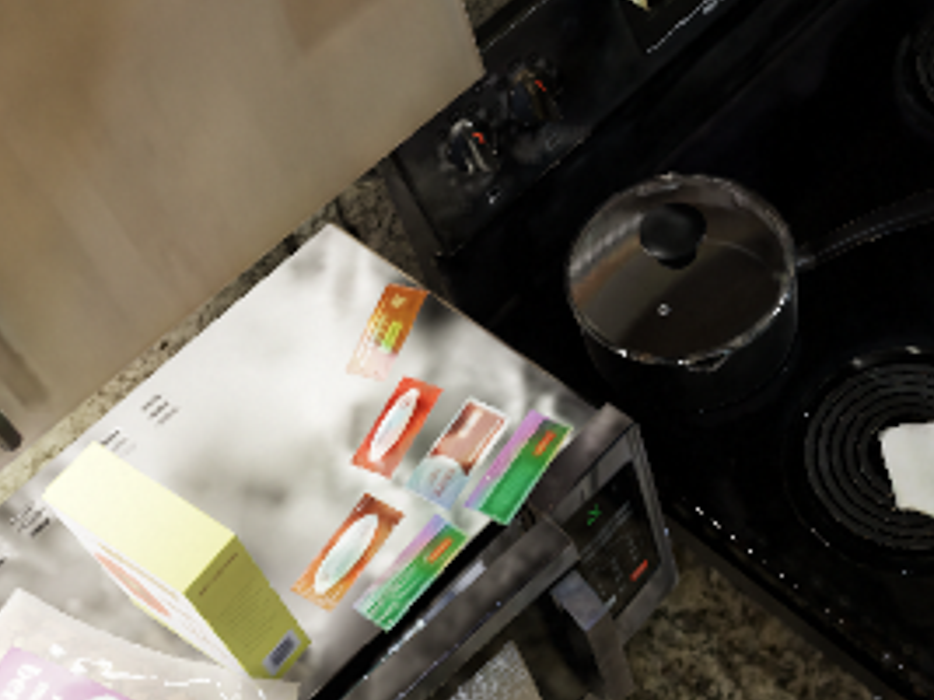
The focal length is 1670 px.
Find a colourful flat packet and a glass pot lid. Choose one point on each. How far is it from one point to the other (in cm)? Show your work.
Colourful flat packet: at (432, 558), depth ≈ 117.8 cm
Glass pot lid: at (694, 257), depth ≈ 145.2 cm
Gap across the image ≈ 28.8 cm
Depth gap = 145.2 − 117.8 = 27.4 cm
Straight-line distance = √(gap across the image² + depth gap²) = √(28.8² + 27.4²) = 39.8 cm
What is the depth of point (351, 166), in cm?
99.7
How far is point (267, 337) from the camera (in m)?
1.312
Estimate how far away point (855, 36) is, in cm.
174.4
